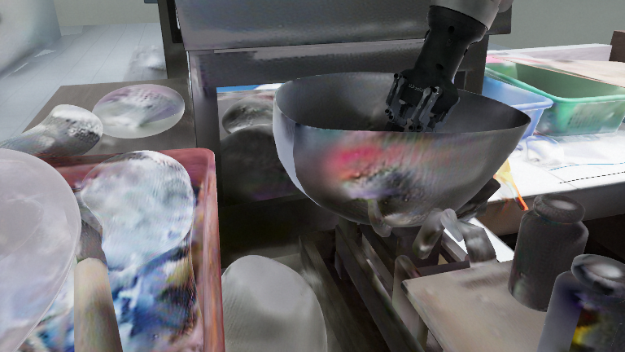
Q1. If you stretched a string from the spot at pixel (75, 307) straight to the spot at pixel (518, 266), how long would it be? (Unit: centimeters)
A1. 33.7 cm

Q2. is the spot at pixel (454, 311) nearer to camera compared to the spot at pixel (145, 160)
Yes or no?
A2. yes

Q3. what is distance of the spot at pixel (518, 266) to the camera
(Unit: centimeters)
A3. 37.4 cm

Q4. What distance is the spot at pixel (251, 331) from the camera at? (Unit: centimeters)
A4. 47.3 cm

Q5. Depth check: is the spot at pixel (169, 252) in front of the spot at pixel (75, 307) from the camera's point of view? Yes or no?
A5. no

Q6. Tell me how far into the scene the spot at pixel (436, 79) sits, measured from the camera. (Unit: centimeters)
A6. 52.9 cm

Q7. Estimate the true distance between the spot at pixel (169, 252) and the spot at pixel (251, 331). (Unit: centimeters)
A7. 12.2 cm

